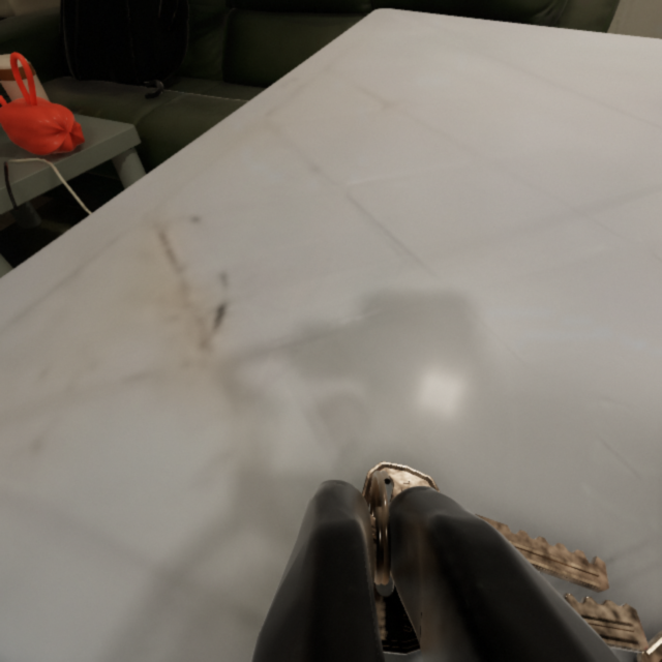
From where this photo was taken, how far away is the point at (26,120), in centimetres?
I'd estimate 84.6 centimetres.
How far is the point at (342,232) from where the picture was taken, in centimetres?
That's 21.6 centimetres.
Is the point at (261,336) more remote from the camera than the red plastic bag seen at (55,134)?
no
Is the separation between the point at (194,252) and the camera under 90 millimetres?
no
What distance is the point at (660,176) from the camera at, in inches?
It's about 10.2 inches away.
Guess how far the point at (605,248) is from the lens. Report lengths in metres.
Roughly 0.207 metres.
